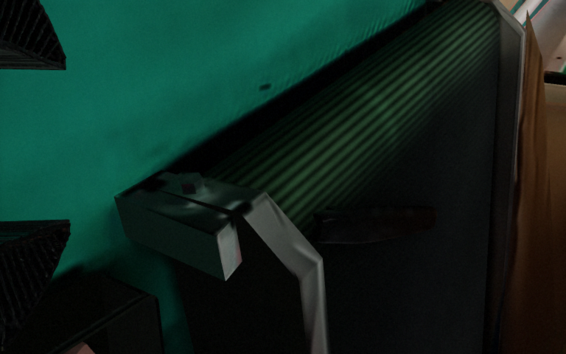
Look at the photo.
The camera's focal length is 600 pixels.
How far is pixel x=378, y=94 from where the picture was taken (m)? 0.48 m
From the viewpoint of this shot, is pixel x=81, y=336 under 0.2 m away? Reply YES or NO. NO
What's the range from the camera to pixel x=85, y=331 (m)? 0.30 m
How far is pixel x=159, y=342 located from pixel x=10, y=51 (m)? 0.23 m
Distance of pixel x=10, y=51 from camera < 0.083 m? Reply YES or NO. NO
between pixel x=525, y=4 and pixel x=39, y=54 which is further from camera pixel x=525, y=4
